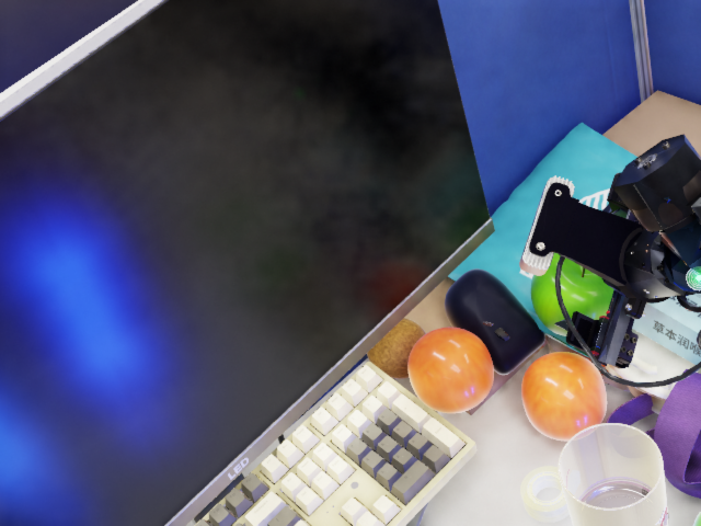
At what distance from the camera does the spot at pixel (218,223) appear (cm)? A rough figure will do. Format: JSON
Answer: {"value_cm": 76}
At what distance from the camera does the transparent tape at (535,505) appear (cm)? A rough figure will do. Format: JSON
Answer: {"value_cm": 95}
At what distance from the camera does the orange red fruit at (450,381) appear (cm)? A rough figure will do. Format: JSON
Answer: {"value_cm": 98}
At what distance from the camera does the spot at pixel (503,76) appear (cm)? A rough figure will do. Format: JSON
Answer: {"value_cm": 110}
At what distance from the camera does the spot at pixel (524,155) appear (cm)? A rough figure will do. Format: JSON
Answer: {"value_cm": 117}
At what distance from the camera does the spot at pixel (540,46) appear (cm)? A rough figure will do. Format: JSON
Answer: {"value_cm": 112}
